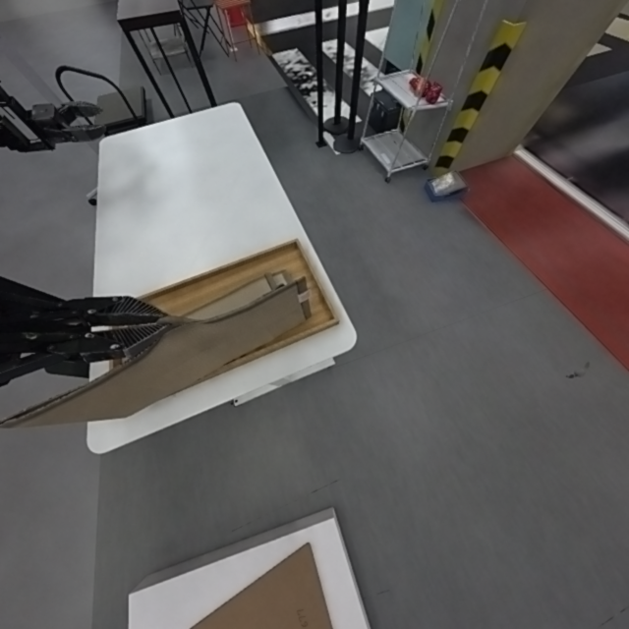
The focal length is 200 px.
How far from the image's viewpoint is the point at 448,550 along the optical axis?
0.872 m

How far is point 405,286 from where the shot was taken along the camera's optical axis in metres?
1.385

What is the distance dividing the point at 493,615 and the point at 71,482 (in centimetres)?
202.6

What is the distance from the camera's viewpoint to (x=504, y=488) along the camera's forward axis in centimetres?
94.3

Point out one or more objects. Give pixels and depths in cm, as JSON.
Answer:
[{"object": "folded tan cloth", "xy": [206, 335], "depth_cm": 30.2}, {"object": "white box", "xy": [162, 591], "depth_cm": 79.9}, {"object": "rack", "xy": [414, 109], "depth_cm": 136.0}, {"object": "wooden tray wall", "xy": [322, 292], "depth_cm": 47.2}]

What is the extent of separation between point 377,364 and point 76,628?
5.756ft

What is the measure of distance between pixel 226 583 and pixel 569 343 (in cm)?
211.5

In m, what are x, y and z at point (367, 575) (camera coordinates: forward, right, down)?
(0.855, 0.226, 1.121)

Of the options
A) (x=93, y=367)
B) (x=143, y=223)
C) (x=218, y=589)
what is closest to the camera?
(x=93, y=367)

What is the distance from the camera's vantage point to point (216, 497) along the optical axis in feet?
3.224

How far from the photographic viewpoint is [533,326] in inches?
48.58

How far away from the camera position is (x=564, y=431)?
1018 mm

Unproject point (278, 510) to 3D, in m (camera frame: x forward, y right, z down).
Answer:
(0.952, -0.172, 0.938)

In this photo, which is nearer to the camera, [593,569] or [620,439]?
[593,569]

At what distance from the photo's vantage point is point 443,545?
87.9 centimetres

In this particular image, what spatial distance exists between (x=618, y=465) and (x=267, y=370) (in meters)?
1.756

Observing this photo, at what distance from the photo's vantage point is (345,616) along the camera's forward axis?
29.52 inches

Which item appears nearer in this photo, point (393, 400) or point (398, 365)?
point (393, 400)
